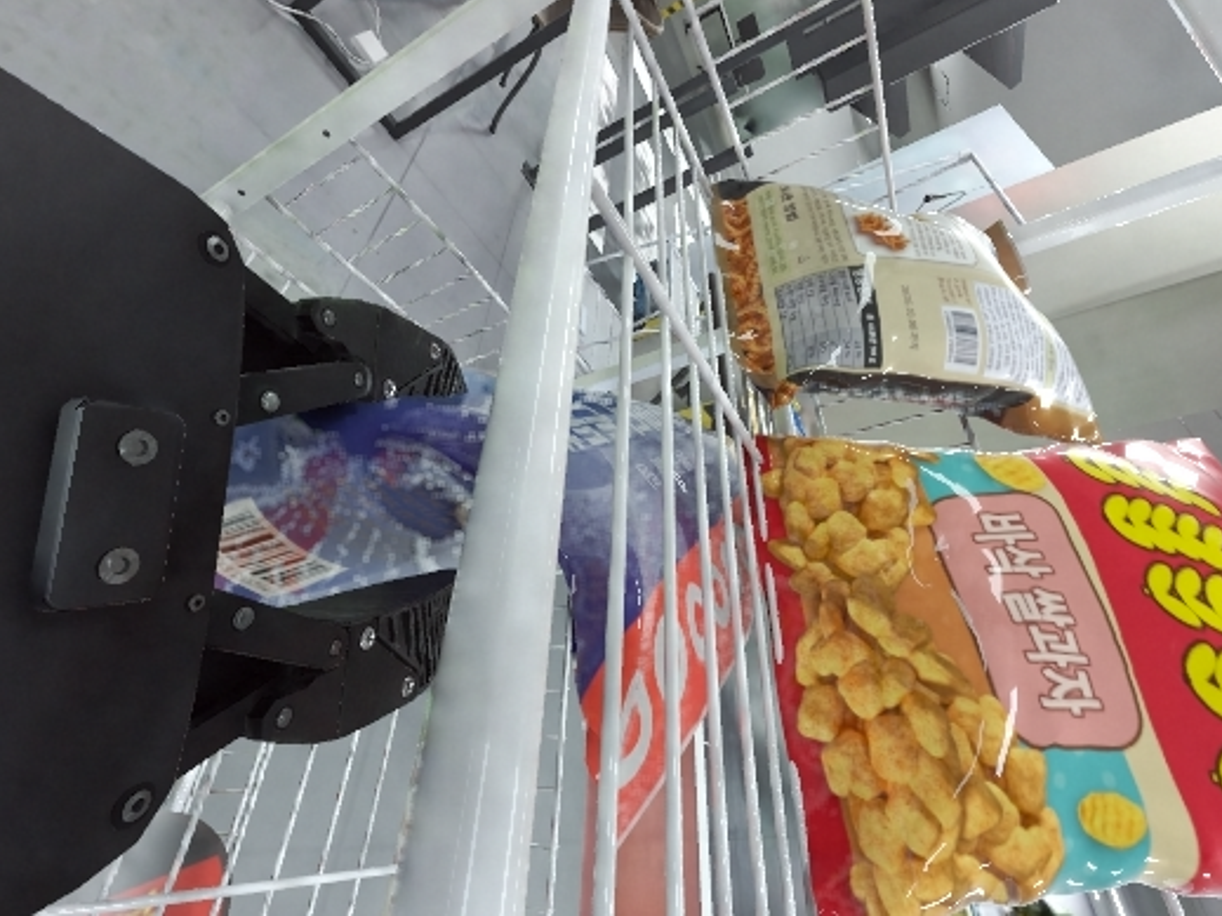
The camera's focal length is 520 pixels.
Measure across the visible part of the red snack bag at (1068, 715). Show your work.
Physical size ≈ 14.3 cm
Opposite edges: (1068, 443), (1068, 894)
Size in pixels = 894 - 443 = 451 px
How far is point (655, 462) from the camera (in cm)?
20.3
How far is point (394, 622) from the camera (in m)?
0.13
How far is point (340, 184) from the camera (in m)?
1.25
